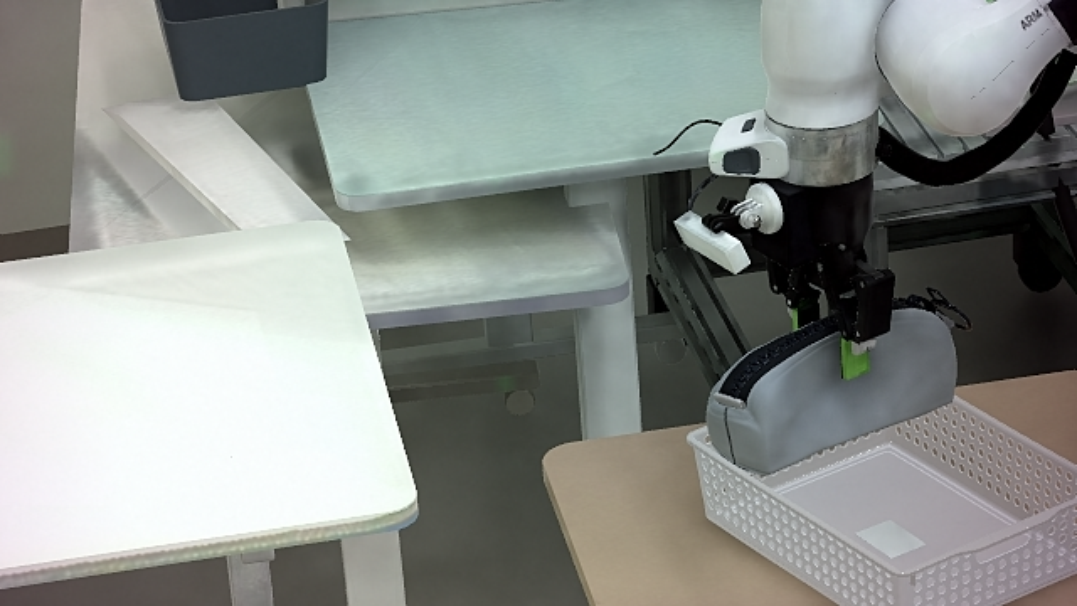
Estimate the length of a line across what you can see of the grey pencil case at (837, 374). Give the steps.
Physical span: about 10.1 cm
Edge pixels: (817, 321), (861, 435)
Apparent span = sqrt((861 - 817)^2 + (435 - 321)^2) = 122 px
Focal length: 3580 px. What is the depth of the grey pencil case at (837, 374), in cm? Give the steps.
Distance = focal length * physical span / apparent span = 3580 * 10.1 / 122 = 296.4 cm
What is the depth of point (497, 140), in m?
3.892
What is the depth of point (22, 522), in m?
2.997
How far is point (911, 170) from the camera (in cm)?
279.8
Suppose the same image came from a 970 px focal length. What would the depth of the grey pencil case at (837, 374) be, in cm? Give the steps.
Distance = focal length * physical span / apparent span = 970 * 10.1 / 122 = 80.3 cm
